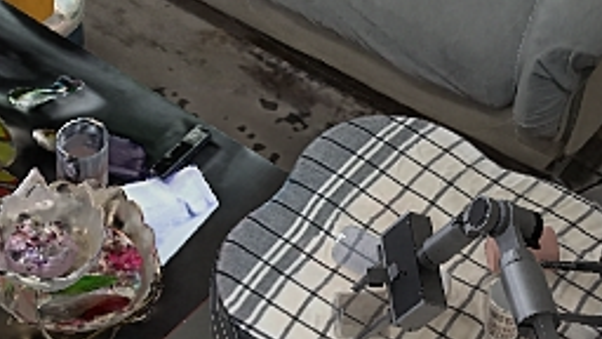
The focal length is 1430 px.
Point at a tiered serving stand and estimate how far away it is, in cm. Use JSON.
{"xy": [67, 243], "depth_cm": 219.4}
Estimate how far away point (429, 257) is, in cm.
210.4
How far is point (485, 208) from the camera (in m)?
2.027
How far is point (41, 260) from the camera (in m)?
2.161
